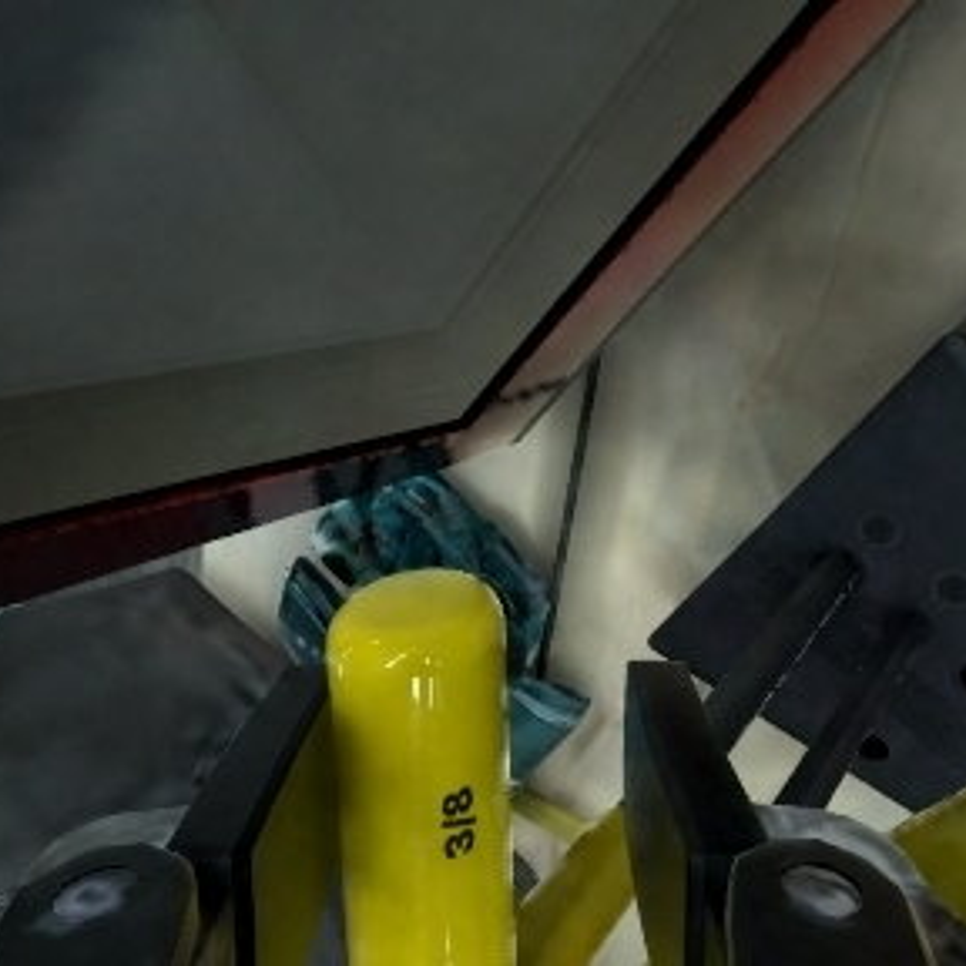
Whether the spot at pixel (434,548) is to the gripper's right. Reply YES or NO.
NO.
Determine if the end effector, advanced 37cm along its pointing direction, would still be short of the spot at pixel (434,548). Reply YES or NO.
NO.
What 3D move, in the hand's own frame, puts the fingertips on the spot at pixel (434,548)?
Left by 3.1cm, down by 4.9cm, forward by 24.9cm.
